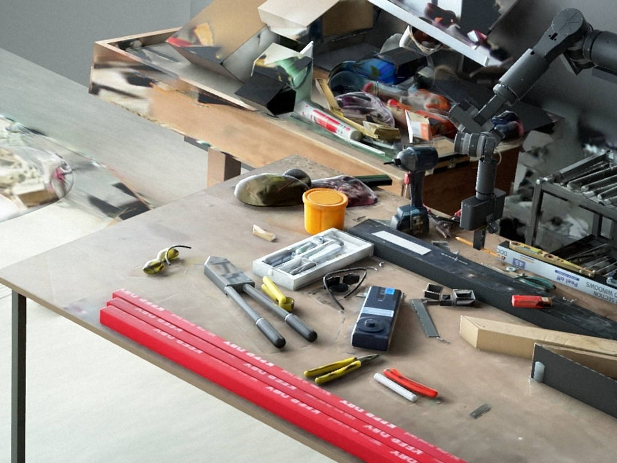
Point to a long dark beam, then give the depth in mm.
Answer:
(494,283), 4562 mm

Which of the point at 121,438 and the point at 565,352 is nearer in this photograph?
the point at 565,352

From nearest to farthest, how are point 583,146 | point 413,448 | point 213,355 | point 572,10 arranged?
point 413,448, point 213,355, point 572,10, point 583,146

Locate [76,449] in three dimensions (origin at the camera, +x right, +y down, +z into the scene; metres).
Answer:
(-0.723, 0.680, 5.371)

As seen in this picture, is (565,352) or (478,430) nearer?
(478,430)

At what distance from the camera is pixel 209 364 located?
406.2 centimetres

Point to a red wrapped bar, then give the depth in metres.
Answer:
(361, 415), 3.905 metres

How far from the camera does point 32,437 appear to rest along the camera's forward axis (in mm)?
5418

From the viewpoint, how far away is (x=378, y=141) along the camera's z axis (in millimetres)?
5851

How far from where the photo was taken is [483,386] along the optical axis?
4149mm

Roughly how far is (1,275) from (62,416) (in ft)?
3.795

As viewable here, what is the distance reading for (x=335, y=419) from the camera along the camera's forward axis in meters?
3.879

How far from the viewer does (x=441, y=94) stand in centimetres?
618.7

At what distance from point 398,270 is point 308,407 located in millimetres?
866

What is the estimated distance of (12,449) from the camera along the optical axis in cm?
473.7

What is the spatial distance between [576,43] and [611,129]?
4.006 ft

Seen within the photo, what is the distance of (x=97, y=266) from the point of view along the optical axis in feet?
15.021

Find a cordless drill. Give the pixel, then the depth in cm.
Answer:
(426, 156), 482.5 cm

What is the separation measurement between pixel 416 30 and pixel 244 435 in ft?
5.516

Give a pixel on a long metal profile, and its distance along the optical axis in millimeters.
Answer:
(589, 283), 4638 millimeters

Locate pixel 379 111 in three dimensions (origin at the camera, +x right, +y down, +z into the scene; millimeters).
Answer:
(245, -412, 5952)
